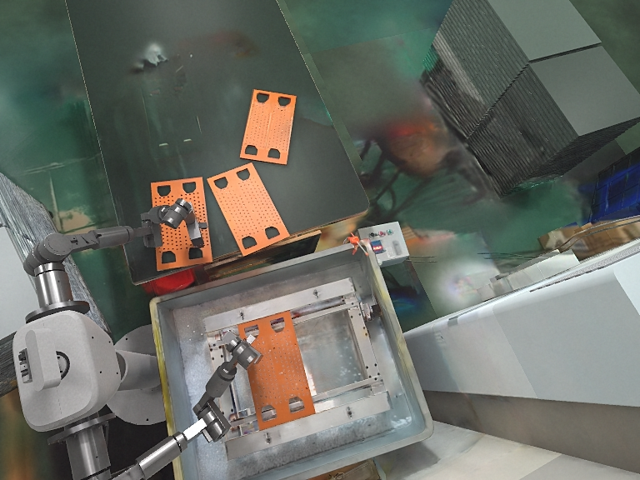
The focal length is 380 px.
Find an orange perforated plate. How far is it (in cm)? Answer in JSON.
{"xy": [268, 387], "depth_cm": 161.1}
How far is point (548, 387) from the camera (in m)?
1.120
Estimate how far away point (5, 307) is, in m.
1.545
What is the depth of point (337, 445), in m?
1.677
